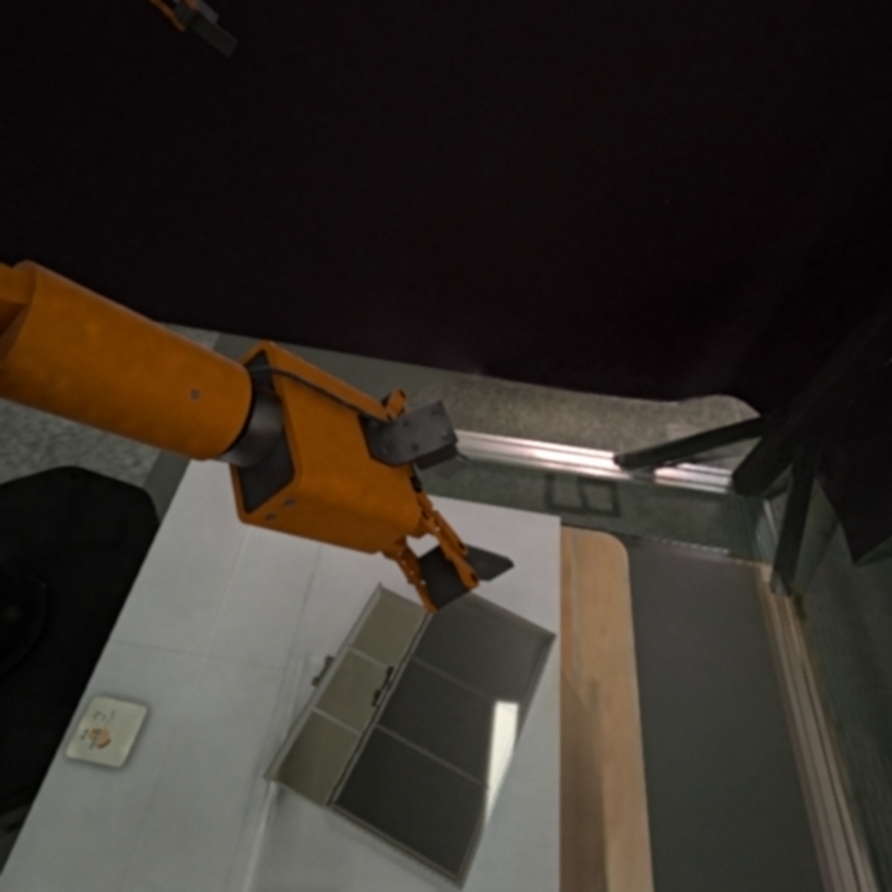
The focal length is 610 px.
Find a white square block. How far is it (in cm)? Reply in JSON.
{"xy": [103, 726], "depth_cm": 60.4}
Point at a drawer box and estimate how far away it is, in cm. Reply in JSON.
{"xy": [435, 736], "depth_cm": 54.4}
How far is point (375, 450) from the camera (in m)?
0.299
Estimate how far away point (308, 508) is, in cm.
25.7
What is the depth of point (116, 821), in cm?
56.4
